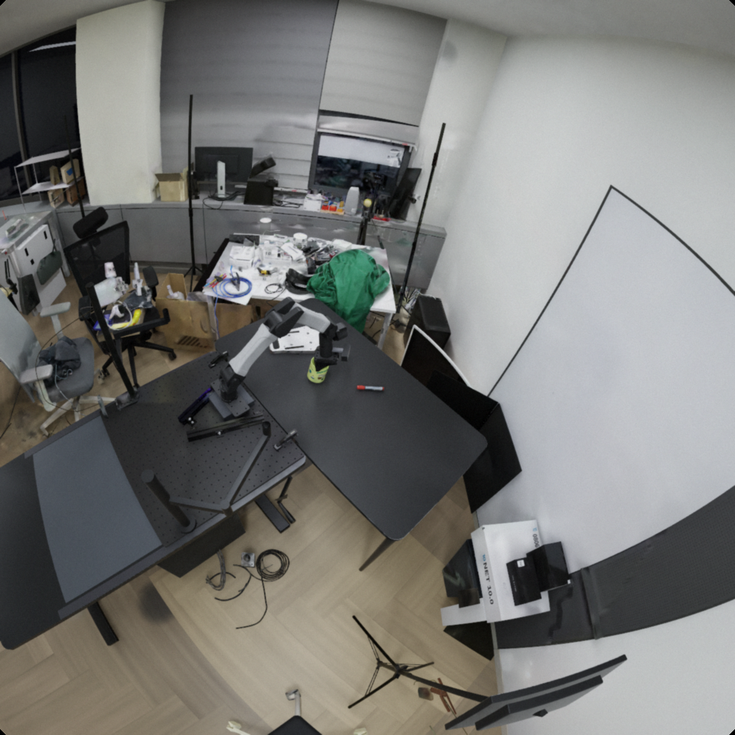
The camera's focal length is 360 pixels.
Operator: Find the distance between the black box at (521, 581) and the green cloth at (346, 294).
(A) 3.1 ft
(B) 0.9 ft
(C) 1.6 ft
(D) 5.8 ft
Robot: (D) 5.8 ft
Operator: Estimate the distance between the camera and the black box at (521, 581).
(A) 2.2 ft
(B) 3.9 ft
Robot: (B) 3.9 ft
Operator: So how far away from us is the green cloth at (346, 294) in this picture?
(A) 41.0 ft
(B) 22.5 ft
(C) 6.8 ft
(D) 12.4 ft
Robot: (C) 6.8 ft
